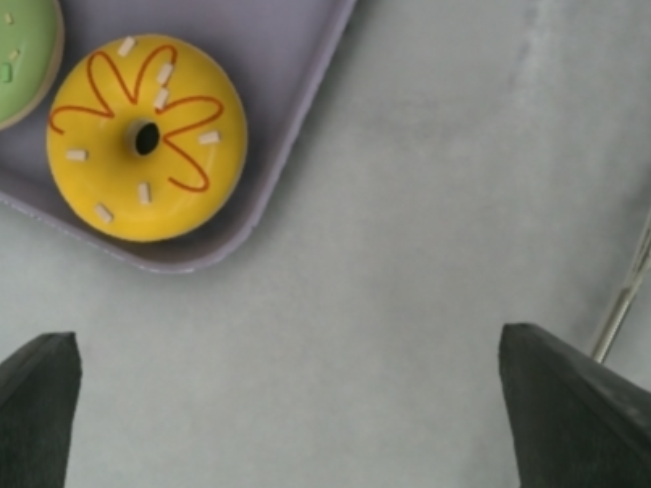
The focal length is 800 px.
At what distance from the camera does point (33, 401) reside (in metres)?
0.119

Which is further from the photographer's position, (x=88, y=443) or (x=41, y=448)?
(x=88, y=443)

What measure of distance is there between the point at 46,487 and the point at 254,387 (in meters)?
0.146

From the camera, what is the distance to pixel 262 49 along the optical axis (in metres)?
0.272

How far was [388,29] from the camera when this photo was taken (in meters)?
0.268

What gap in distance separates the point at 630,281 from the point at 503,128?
0.215 ft

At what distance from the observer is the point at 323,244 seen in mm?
268

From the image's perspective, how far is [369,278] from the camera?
0.265 m

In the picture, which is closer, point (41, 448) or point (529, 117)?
point (41, 448)

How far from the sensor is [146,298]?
0.911ft

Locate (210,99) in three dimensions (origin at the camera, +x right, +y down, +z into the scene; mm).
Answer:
(-36, -45, 247)

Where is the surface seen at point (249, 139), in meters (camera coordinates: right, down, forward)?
(-0.026, -0.035, 0.271)

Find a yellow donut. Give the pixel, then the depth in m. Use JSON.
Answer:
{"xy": [178, 71], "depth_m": 0.249}

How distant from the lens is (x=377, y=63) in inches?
10.54

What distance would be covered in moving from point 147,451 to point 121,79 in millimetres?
126

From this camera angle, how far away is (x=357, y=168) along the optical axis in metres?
0.267

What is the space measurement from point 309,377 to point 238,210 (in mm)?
61

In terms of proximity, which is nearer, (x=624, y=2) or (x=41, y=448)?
(x=41, y=448)
